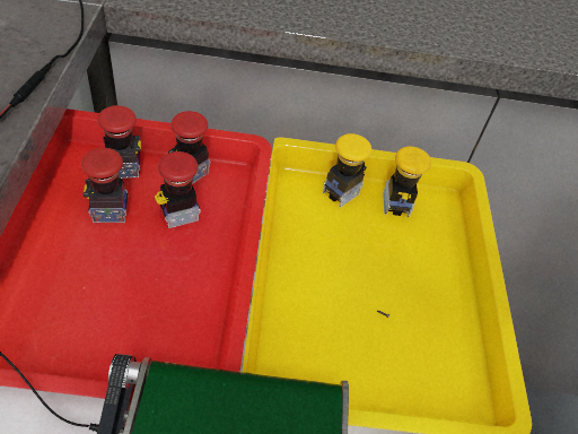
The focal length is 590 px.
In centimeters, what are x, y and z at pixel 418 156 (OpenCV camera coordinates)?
(13.1, -6.1, 60.2)

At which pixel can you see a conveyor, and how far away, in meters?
(108, 416), 0.417 meters

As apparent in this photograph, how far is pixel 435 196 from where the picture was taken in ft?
2.208

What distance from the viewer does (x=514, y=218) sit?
3.028ft

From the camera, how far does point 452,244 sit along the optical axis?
630 mm

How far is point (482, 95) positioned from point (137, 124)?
42.9 cm

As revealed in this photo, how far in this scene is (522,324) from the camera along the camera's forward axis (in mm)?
1152

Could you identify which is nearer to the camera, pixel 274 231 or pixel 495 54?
pixel 274 231

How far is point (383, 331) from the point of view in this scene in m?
0.552

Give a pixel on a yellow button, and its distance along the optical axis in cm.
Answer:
(414, 165), 59.4 cm

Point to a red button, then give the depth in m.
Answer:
[183,205], 0.584 m

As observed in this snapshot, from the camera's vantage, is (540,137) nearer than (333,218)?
No

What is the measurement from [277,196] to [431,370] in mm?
241

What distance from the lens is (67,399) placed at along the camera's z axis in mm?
482

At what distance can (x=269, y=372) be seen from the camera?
514 millimetres

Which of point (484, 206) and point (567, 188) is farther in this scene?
point (567, 188)

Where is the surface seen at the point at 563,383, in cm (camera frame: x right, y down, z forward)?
(61.3, 37.1, 132.0)

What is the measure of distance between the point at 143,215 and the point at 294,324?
0.194 metres

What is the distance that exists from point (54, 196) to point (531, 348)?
3.281 feet

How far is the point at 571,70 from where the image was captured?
0.697m
